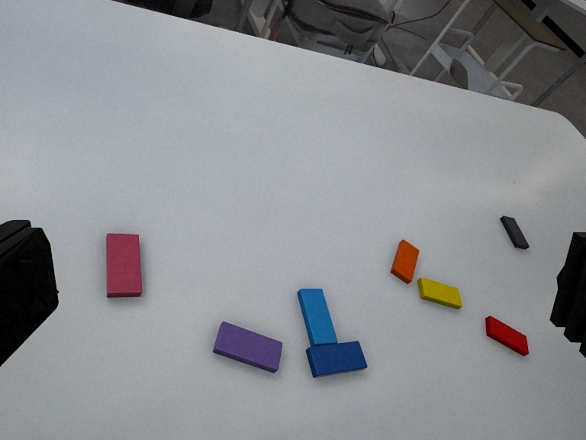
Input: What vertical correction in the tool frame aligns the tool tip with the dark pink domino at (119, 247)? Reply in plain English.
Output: The gripper should go 80 mm down.
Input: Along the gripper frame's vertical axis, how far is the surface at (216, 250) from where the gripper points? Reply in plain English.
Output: It's 99 mm down.
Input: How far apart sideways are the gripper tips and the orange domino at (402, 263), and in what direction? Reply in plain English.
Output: Roughly 92 mm right.
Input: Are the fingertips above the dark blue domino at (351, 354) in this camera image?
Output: Yes.
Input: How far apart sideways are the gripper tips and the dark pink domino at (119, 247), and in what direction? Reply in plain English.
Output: Roughly 116 mm left.
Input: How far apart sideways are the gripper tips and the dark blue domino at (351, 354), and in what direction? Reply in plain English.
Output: Roughly 36 mm right.
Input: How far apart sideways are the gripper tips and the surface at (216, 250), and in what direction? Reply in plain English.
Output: Roughly 62 mm left.
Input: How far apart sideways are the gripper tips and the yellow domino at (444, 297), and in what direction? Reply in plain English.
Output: Roughly 129 mm right.
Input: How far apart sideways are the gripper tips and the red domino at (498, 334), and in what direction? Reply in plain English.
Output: Roughly 179 mm right.
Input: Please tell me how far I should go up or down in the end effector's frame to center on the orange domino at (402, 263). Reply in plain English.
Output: The gripper should go 141 mm down.
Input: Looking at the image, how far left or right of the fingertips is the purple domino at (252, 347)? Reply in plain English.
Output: For the purple domino at (252, 347): 31 mm left.
